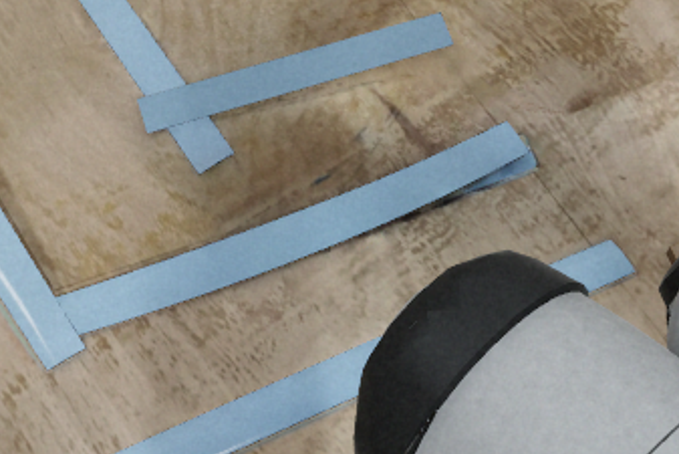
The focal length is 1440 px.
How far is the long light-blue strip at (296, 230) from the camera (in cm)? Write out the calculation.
Actual size: about 40.8 cm
Opposite edges: (68, 320), (522, 143)
Size in pixels = sqrt((522 - 68)^2 + (320 - 143)^2) = 487 px
Distance = focal length * actual size / size in pixels = 1440 * 40.8 / 487 = 120.6 cm
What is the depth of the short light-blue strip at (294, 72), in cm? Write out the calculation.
Actual size: about 28.5 cm
Opposite edges: (141, 116), (446, 29)
Size in pixels = sqrt((446 - 141)^2 + (116 - 29)^2) = 317 px
Distance = focal length * actual size / size in pixels = 1440 * 28.5 / 317 = 129.5 cm
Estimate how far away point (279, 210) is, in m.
1.225
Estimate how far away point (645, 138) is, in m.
1.259
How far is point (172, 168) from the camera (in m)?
1.242
